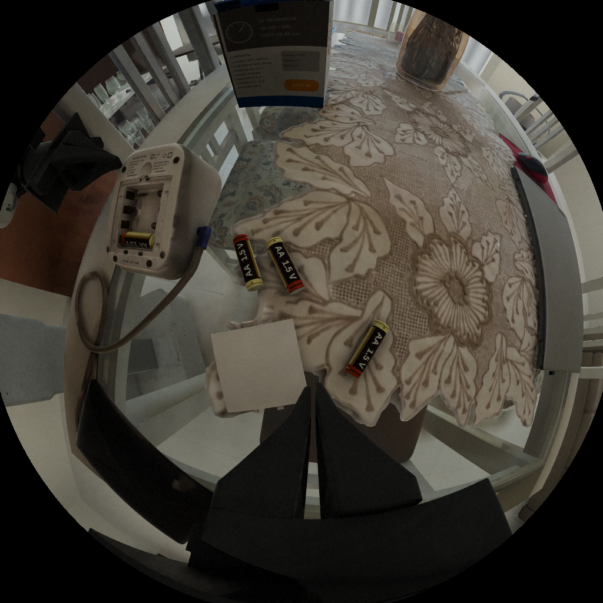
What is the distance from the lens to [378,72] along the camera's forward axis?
0.257 m

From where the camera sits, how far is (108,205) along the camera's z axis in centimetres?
20.3

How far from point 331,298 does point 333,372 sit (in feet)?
0.201

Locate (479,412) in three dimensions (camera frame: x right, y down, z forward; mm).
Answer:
(199, 124, 162)

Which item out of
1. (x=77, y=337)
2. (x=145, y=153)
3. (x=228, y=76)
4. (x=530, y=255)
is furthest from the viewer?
(x=228, y=76)

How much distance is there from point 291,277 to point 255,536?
6.23 inches

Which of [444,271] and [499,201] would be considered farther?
[499,201]

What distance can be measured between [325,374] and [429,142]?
0.339 metres

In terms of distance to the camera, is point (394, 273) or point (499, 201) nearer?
point (394, 273)

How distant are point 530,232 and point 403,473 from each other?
40.8 centimetres

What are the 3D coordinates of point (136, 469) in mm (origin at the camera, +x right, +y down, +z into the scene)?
(-179, 182, 135)

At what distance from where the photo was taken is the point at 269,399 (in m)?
0.164

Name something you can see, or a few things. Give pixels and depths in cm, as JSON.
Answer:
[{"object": "flat black case", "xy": [120, 453], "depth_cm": 13.6}, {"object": "white blood pressure monitor", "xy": [175, 207], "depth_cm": 14.0}, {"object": "grey laptop", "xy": [543, 310], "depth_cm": 17.0}]

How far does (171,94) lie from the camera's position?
225 mm

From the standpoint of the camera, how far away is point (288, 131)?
212 mm

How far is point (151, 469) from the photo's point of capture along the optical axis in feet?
0.451

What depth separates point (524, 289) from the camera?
0.185 metres

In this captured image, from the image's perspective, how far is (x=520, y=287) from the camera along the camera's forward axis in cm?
18.5
